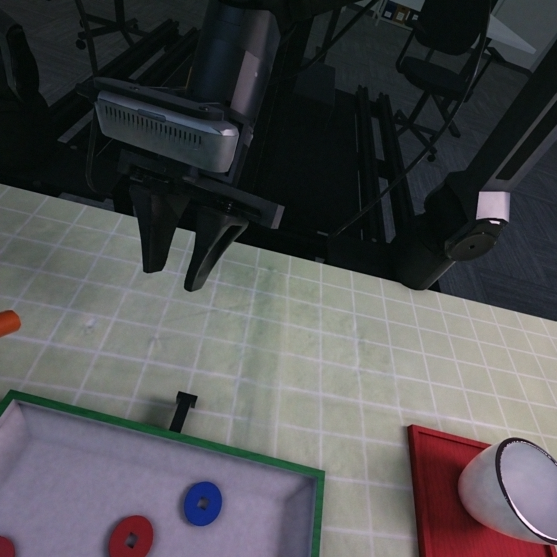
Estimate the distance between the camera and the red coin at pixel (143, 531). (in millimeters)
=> about 248 millimeters
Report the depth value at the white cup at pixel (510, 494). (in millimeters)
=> about 324 millimeters
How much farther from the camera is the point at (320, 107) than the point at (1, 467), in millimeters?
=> about 534 millimeters
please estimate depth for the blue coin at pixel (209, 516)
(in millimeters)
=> about 263 millimeters
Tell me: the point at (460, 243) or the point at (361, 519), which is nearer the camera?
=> the point at (361, 519)
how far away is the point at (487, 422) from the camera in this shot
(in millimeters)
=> about 395 millimeters
